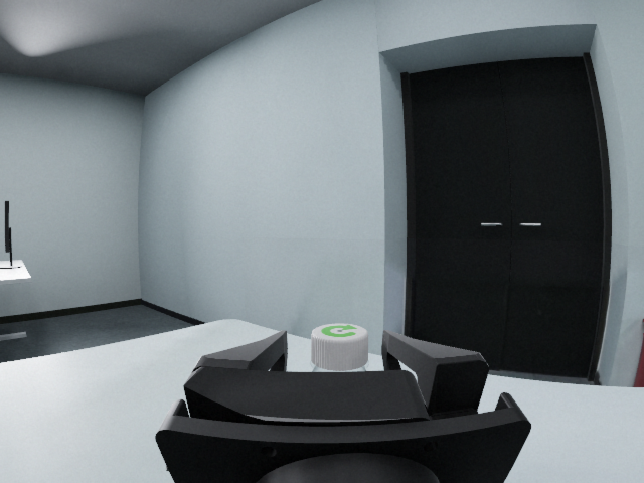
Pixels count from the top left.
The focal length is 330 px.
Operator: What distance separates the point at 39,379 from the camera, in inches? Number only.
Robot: 17
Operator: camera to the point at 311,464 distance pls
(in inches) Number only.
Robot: 3
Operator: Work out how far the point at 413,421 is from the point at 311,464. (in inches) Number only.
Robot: 1
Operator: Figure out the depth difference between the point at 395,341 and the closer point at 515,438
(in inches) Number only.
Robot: 3
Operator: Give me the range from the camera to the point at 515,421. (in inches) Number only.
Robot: 3
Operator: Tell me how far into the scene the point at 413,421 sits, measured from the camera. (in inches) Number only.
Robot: 3
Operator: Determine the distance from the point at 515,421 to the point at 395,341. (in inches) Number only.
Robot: 3
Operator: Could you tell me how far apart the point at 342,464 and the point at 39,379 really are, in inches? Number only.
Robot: 27
